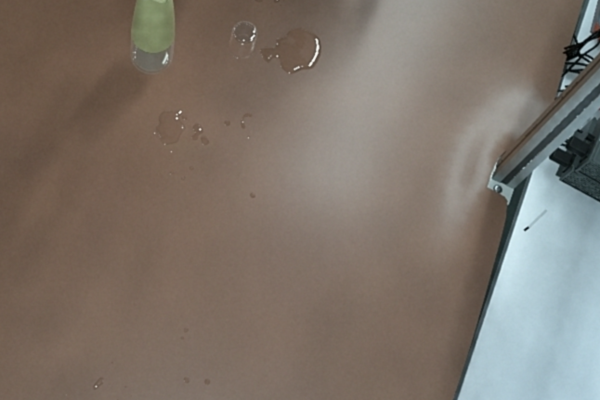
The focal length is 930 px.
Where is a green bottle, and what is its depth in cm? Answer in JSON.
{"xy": [156, 31], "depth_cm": 147.0}
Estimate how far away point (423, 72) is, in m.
1.632
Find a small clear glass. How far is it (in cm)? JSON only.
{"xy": [240, 39], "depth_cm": 157.4}
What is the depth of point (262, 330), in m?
1.414
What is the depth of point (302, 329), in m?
1.418
